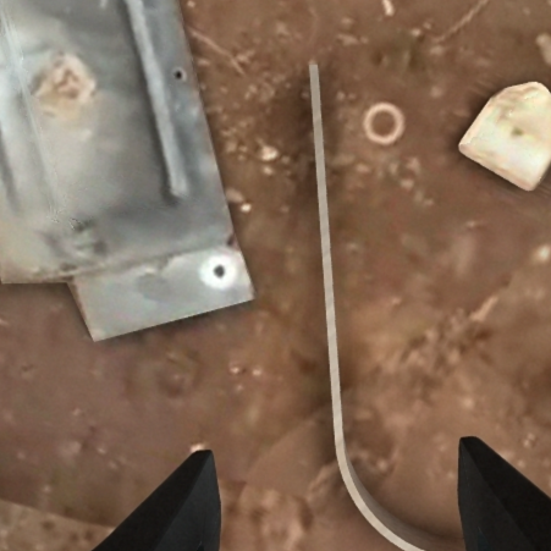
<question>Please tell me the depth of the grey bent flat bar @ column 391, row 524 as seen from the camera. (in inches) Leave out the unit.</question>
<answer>10.4</answer>
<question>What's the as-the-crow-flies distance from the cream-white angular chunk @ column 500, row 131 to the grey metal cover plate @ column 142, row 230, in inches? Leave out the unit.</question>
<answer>5.7</answer>
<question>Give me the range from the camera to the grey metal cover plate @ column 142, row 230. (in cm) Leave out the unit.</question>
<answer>27.3</answer>
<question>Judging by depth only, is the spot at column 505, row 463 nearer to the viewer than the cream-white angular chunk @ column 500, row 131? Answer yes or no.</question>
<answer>yes</answer>
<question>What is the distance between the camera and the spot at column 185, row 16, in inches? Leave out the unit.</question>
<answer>10.8</answer>
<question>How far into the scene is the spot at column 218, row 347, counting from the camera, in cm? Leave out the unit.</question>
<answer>27.9</answer>
